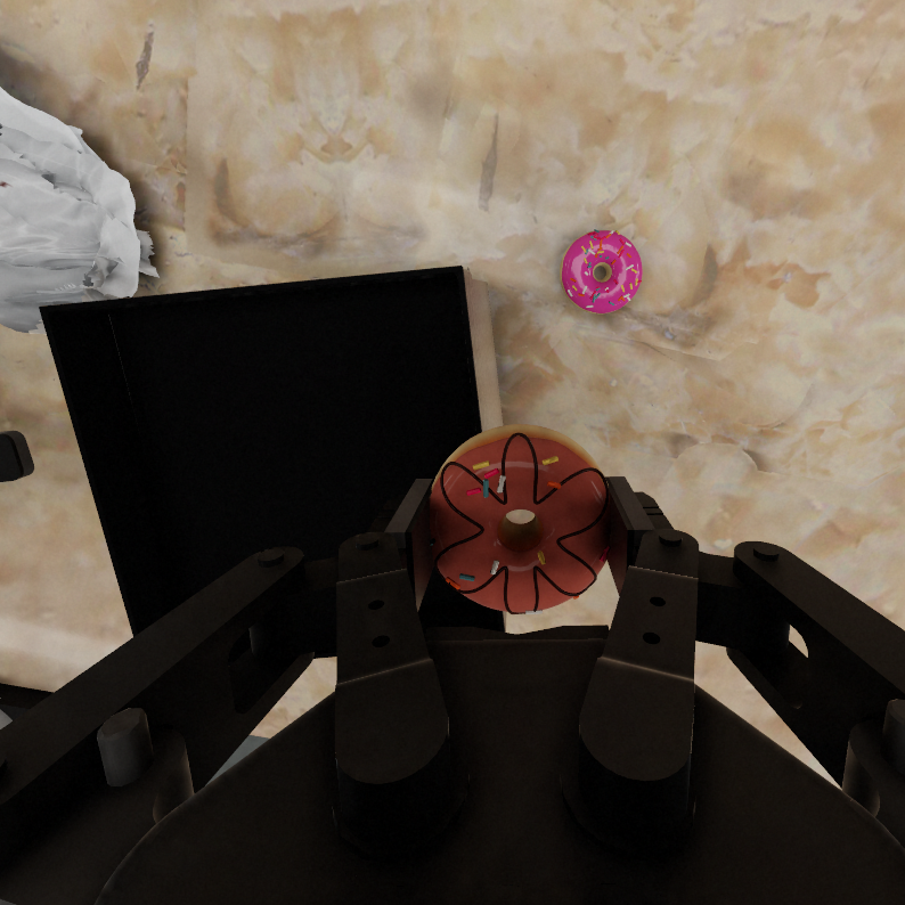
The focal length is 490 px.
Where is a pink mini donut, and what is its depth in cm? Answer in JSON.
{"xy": [595, 246], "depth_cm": 31.7}
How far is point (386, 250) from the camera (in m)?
0.339
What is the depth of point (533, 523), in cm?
14.6
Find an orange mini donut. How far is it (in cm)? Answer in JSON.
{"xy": [504, 484], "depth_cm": 13.0}
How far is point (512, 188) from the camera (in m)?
0.332
